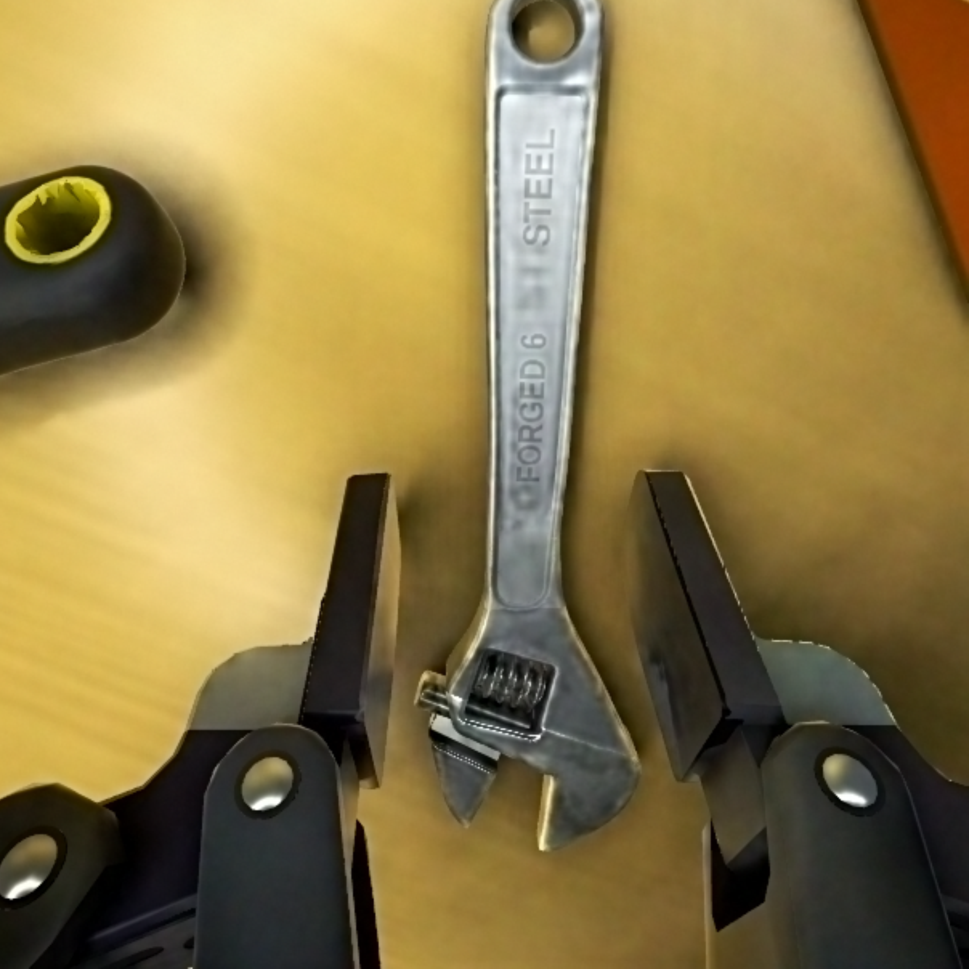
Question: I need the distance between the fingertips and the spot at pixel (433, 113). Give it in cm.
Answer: roughly 6.3 cm

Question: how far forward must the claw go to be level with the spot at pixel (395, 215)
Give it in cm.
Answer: roughly 3.0 cm

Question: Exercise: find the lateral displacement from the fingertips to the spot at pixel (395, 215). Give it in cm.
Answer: left by 1.9 cm

